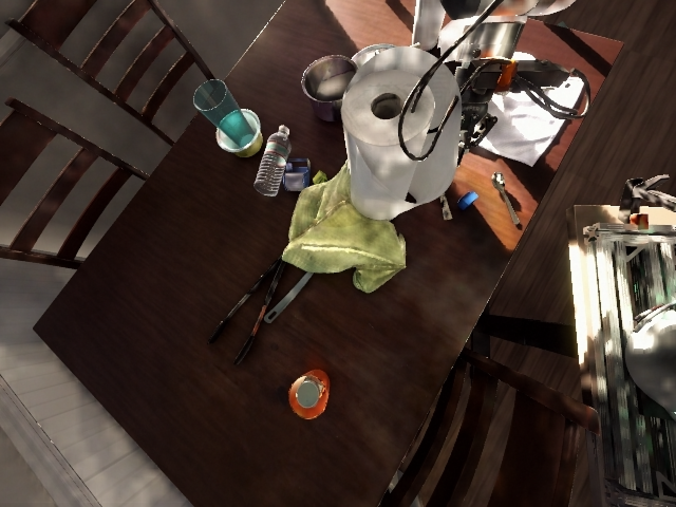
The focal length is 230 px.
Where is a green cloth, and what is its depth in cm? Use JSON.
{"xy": [357, 238], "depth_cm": 52.1}
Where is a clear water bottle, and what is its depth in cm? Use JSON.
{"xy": [273, 163], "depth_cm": 59.4}
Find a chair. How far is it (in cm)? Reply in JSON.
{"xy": [60, 18], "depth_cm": 73.1}
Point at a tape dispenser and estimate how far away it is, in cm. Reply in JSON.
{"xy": [300, 183], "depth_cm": 59.2}
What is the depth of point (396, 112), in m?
0.344
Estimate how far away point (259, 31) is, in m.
1.348
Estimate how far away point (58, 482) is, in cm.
42.6
